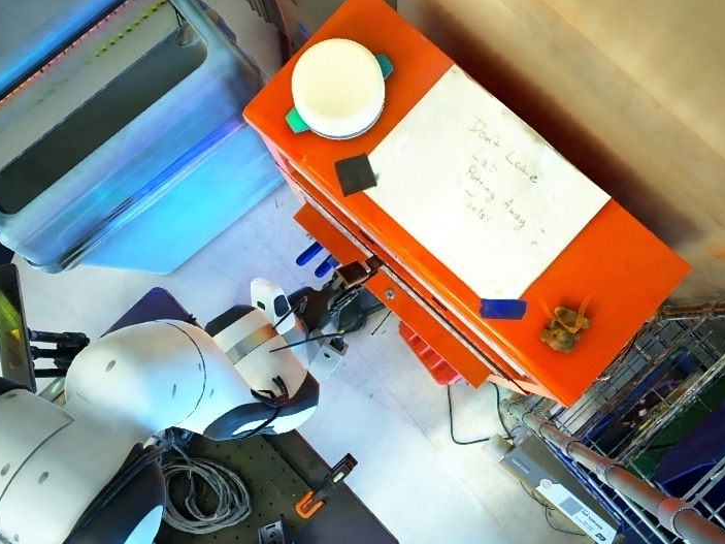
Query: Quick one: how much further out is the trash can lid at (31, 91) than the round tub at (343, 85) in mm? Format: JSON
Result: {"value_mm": 249}
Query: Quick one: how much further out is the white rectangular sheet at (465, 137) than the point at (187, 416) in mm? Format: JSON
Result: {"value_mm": 257}
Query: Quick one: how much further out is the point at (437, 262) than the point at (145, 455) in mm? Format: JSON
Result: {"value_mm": 368}
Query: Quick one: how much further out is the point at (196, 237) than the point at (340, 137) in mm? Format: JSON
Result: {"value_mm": 863}
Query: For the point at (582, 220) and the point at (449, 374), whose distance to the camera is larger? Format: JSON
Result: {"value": "point at (449, 374)"}
